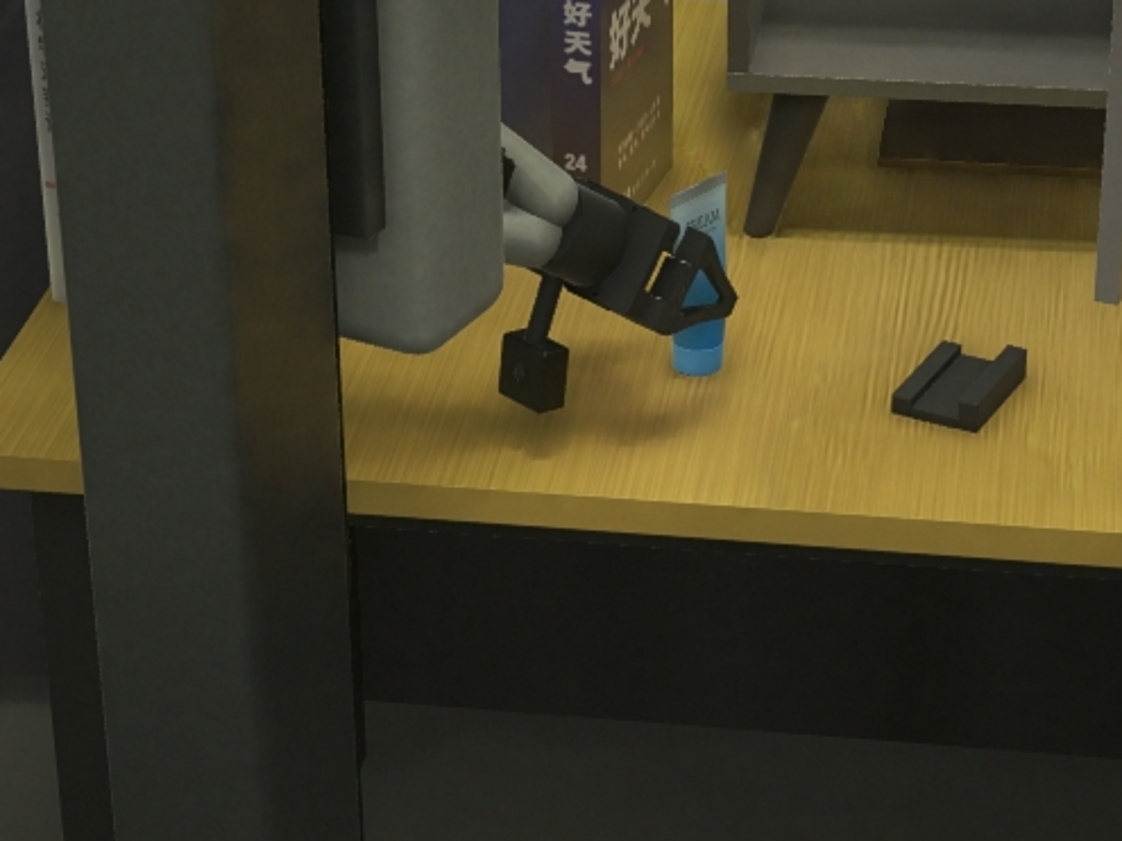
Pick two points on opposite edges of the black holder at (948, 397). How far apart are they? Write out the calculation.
Actual span ≈ 6.9 cm
Edge pixels: (904, 382), (1012, 390)
Apparent span = √((1012 - 904)² + (390 - 382)²) = 108 px
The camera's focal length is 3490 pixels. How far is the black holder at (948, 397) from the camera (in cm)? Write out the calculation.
Distance = focal length × actual span / apparent span = 3490 × 6.9 / 108 = 223.0 cm
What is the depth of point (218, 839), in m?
1.89
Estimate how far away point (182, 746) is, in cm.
187.4
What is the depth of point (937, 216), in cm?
245.3
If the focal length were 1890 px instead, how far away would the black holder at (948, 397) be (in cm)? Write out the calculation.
Distance = focal length × actual span / apparent span = 1890 × 6.9 / 108 = 120.8 cm
